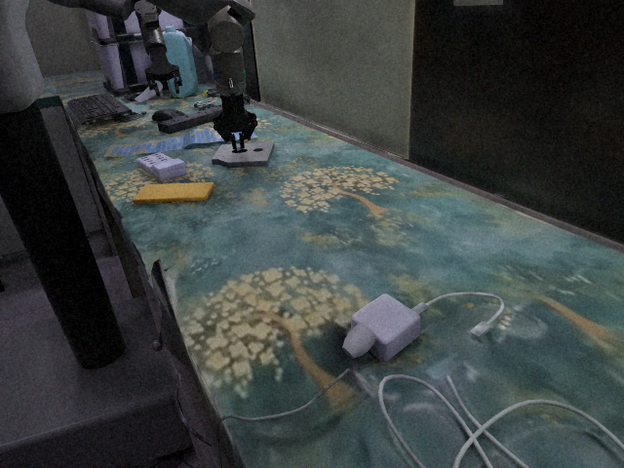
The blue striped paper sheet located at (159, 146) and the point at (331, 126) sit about 439 mm from each other.
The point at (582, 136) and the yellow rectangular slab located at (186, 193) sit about 633 mm from each other.
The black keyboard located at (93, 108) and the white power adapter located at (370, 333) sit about 1363 mm from each other.
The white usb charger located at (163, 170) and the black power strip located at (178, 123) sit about 373 mm from each other.
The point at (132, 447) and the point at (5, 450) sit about 269 mm from each other.
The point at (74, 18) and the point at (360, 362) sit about 2570 mm from each other.
